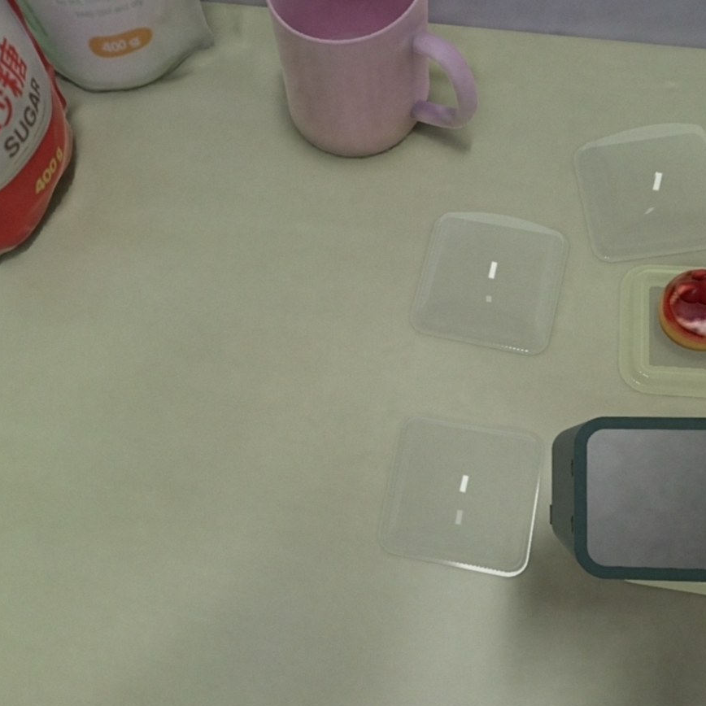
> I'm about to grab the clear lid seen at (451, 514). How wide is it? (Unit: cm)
7.3 cm
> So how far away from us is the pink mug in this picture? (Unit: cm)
45.2 cm
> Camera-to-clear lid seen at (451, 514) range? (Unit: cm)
42.2 cm
